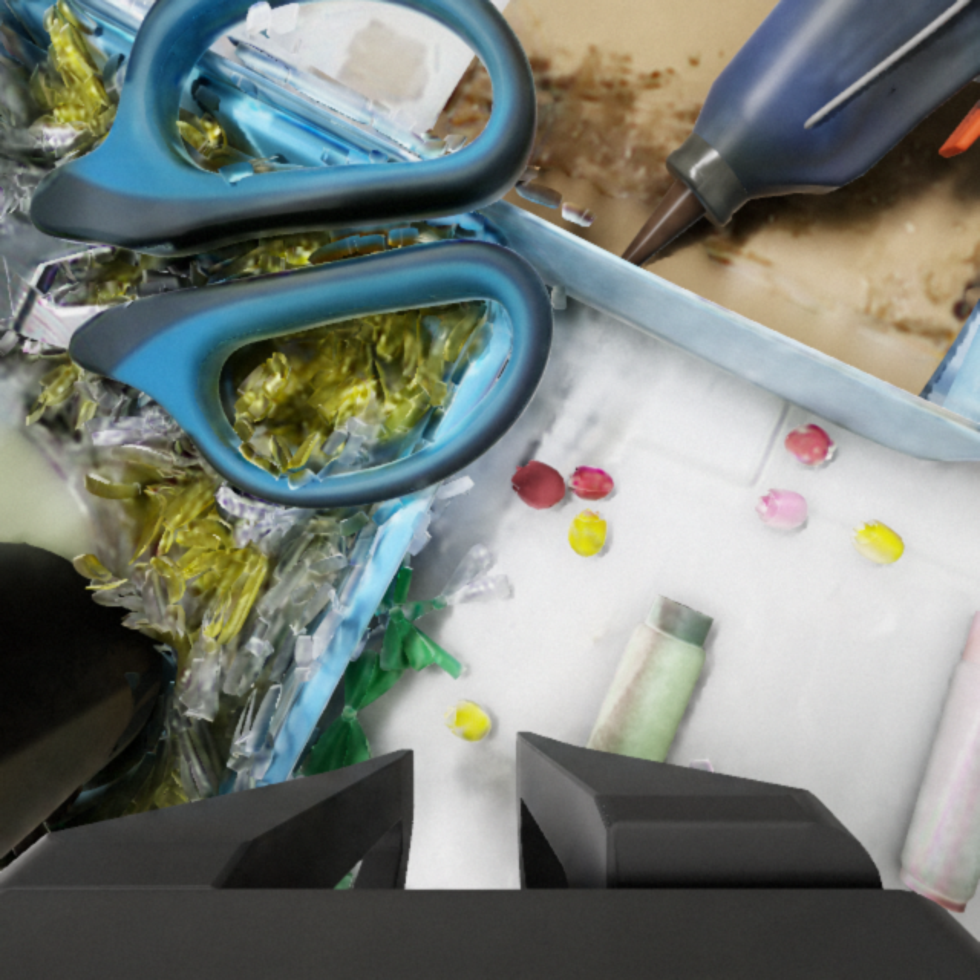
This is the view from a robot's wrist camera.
How far do I shift left or right to line up with the light green tube at (633, 700)? Answer in a sentence.
Seen from the wrist camera, the light green tube at (633, 700) is offset from the fingertips by 0.035 meters to the right.
If the jaws kept going straight ahead, would they pass within 0.02 meters of the clear plastic bow at (473, 565)?
No
depth of the clear plastic bow at (473, 565)
Answer in a sentence.
From the lens, the clear plastic bow at (473, 565) is about 0.134 meters away.
does the gripper need to shift right to line up with the pink bead at (781, 510)
Yes
Of pixel (797, 435) and pixel (467, 132), which do my fingertips lie closer to? Answer in a sentence.
Between pixel (467, 132) and pixel (797, 435), the end-of-arm tool is nearest to pixel (797, 435).
Which direction, left or right, aligns the end effector with pixel (627, 222)? Answer in a sentence.
To bring the tool in line with pixel (627, 222), nudge it right.
If the gripper moves 0.0074 meters in the direction it points, is it still short of pixel (627, 222), or not?
Yes
Which way in the onboard image, up or down, gets the tool pointing at the pink bead at (781, 510)? Answer in a sentence.
Per the wrist feed, pointing the jaws at the pink bead at (781, 510) needs a move up.
